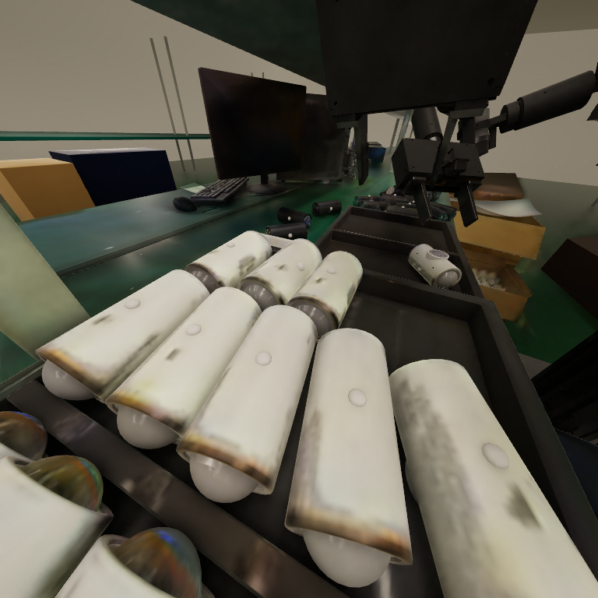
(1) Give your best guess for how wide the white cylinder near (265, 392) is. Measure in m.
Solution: roughly 0.048 m
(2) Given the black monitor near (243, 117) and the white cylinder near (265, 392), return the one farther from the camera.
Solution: the black monitor
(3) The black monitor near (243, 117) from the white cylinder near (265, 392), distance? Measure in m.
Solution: roughly 1.038 m
